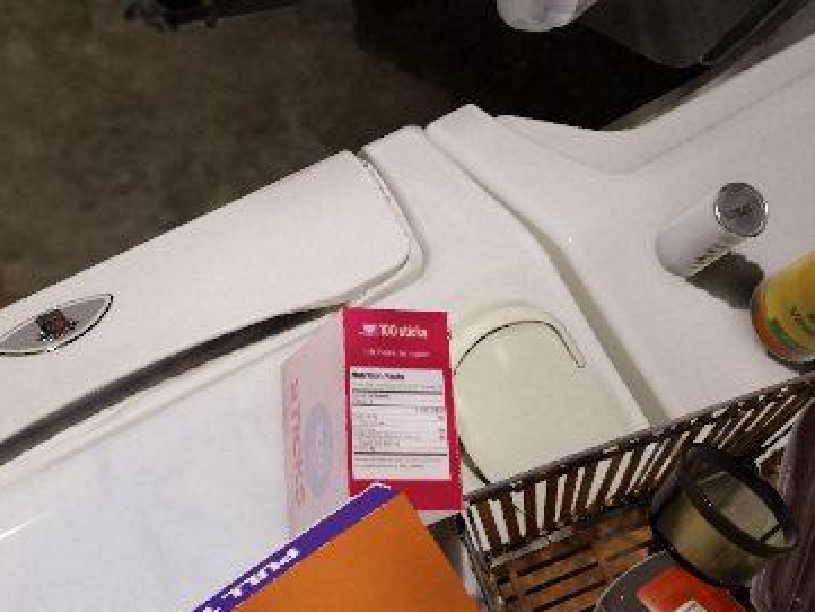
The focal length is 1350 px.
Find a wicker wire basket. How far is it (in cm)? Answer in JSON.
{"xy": [755, 436], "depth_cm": 92.5}
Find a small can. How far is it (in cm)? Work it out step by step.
Pixel: (734, 206)
Opposite edges: (659, 259), (762, 197)
Apparent size = √((762 − 659)² + (259 − 197)²) = 120 px
Actual size ≈ 9.1 cm
Distance from the camera = focal length × actual size ÷ apparent size = 1350 × 9.1 ÷ 120 = 102.4 cm
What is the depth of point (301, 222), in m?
1.006
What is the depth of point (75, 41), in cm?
194.9
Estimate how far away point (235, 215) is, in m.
1.015
